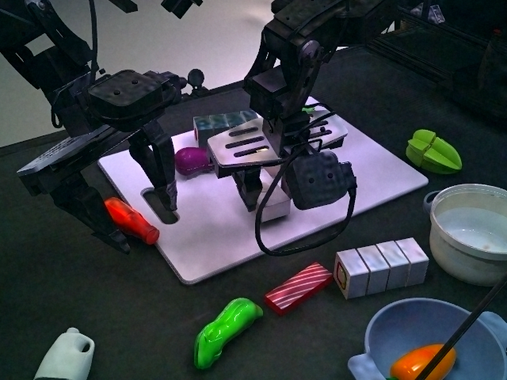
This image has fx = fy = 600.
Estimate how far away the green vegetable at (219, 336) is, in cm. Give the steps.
Real size ≈ 7.7 cm
Edge pixels: (198, 357), (254, 303)
Apparent size = √((254 - 198)² + (357 - 303)²) = 78 px
Depth = focal length · real size / apparent size = 600 · 7.7 / 78 = 59.2 cm
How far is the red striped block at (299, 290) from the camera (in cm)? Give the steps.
Real size ≈ 2.8 cm
Edge pixels: (291, 277), (306, 299)
Apparent size = √((306 - 291)² + (299 - 277)²) = 27 px
Depth = focal length · real size / apparent size = 600 · 2.8 / 27 = 62.2 cm
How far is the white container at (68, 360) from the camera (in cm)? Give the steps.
Real size ≈ 4.2 cm
Edge pixels: (48, 351), (89, 370)
Apparent size = √((89 - 48)² + (370 - 351)²) = 45 px
Depth = focal length · real size / apparent size = 600 · 4.2 / 45 = 56.0 cm
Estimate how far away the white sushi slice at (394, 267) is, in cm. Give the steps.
Real size ≈ 5.0 cm
Edge pixels: (389, 241), (399, 287)
Apparent size = √((399 - 389)² + (287 - 241)²) = 47 px
Depth = focal length · real size / apparent size = 600 · 5.0 / 47 = 63.8 cm
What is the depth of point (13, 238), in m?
0.710
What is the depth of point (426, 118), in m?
0.941
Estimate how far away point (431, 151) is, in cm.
80.8
